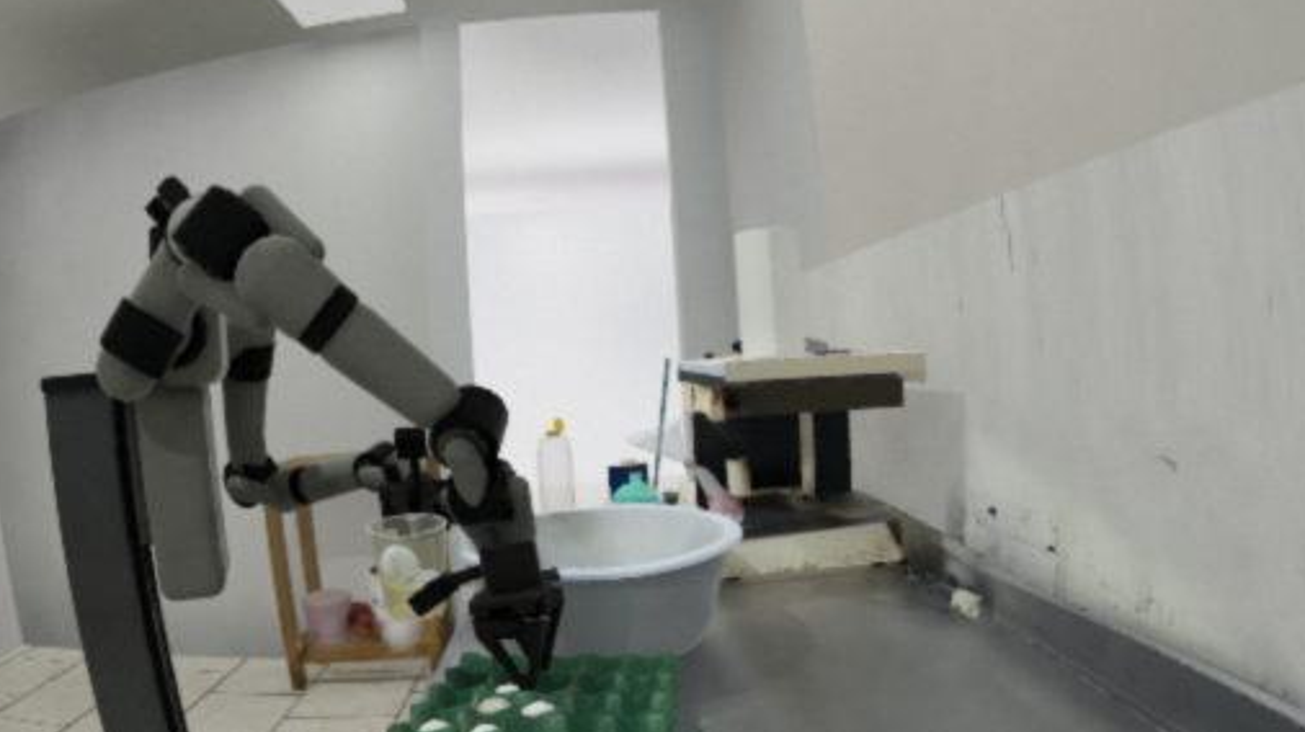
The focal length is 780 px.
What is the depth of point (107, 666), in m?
0.873
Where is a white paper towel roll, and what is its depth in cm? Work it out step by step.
Location: (759, 328)
Endpoints: (765, 229), (774, 358)
Size in the image = √((774 − 765)² + (358 − 229)²) = 129 px
Physical size ≈ 19.7 cm
Depth = focal length × physical size / size in the image = 780 × 19.7 / 129 = 119.1 cm
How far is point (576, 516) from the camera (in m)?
1.248
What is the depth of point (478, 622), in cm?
70.1
